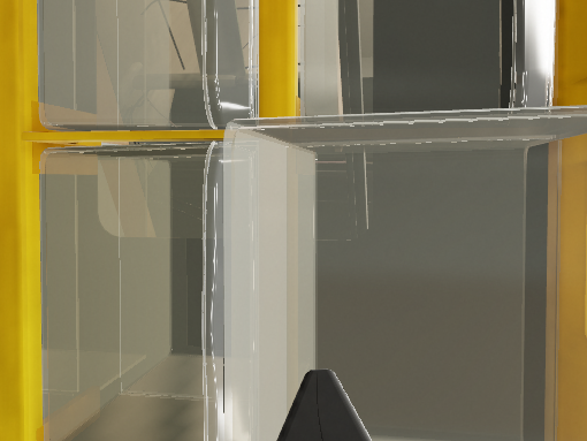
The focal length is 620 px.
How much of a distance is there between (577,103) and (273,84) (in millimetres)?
93

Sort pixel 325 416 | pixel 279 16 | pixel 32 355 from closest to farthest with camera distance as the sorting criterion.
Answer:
1. pixel 325 416
2. pixel 279 16
3. pixel 32 355

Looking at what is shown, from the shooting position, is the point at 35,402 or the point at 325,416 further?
the point at 35,402

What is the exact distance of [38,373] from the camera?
0.231 m

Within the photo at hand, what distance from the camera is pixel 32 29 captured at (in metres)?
0.222

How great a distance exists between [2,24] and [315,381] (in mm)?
179

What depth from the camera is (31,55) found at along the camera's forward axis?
0.221m

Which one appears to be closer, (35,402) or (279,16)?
(279,16)

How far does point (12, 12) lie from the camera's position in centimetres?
21.4

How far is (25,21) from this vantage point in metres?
0.217

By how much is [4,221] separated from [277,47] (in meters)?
0.113

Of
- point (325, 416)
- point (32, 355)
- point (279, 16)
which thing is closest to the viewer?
point (325, 416)

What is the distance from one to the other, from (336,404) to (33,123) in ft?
0.575

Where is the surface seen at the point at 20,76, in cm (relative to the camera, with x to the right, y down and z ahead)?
(-9.4, -5.0, 21.6)

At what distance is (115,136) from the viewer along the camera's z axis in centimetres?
21.2

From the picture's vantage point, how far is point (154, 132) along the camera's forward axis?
21.0 cm

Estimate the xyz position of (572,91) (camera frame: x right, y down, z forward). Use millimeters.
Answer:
(83, -38, 183)

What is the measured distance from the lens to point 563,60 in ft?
0.604

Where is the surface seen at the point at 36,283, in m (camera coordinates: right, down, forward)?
(-0.093, 0.023, 0.228)

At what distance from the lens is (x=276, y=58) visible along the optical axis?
200 millimetres
